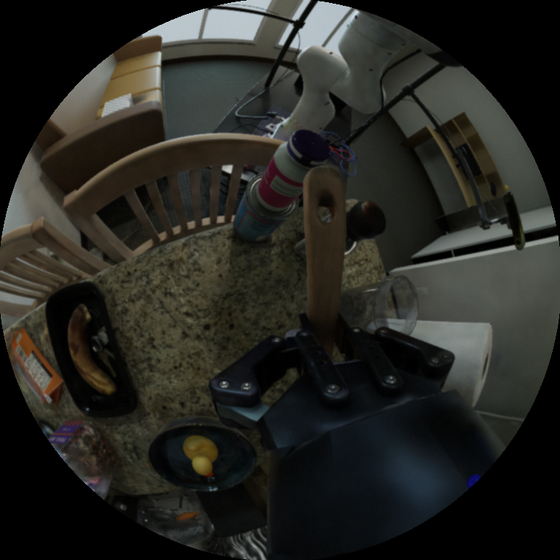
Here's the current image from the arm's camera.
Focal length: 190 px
Q1. When you look at this picture and think about how far things are from the camera, which would you say is nearer, the surface at (485, 270) or the blue can at (249, 219)?
A1. It's the blue can at (249, 219).

Q2. When you look at this picture and think about how far things are from the camera, which would you say is nearer, the keys at (100, 340) or the surface at (327, 411)?
A2. It's the surface at (327, 411).

Q3. When you look at this picture and think about how far things are from the camera, which would you say is nearer, the wooden spoon at (327, 238) or the wooden chair at (160, 162)?
A3. It's the wooden spoon.

Q4. When you look at this picture and think about how far things are from the camera, which would you say is nearer, the banana at (76, 336) or the purple-capped bottle at (311, 155)?
A4. It's the purple-capped bottle.

